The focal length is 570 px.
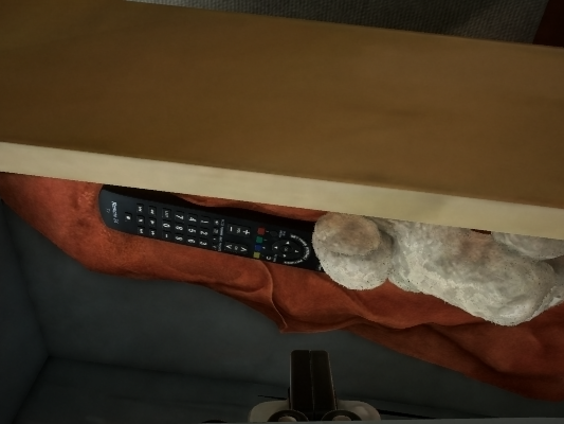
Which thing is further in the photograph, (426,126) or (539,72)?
(539,72)

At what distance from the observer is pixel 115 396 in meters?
0.632

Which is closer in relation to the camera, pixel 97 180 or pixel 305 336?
pixel 97 180

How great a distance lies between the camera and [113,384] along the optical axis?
644 mm

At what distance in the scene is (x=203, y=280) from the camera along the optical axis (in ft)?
1.790

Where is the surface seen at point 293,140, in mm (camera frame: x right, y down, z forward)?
(6, -36, 282)

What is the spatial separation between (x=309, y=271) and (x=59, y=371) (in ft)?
1.117

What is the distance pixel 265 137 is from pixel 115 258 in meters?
0.285

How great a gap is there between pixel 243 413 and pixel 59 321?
22.7cm

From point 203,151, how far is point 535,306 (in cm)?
24.1

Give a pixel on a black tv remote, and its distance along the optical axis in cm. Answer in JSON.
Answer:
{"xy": [280, 233], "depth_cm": 46.4}

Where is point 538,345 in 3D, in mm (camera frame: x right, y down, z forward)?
(253, 131, 559)

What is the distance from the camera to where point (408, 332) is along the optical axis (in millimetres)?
557

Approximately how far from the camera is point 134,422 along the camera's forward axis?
1.999 ft

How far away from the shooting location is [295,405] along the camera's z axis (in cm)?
16.3

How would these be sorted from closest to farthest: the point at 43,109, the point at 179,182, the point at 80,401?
the point at 179,182 → the point at 43,109 → the point at 80,401

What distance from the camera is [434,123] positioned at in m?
0.306

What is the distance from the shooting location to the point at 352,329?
0.574 meters
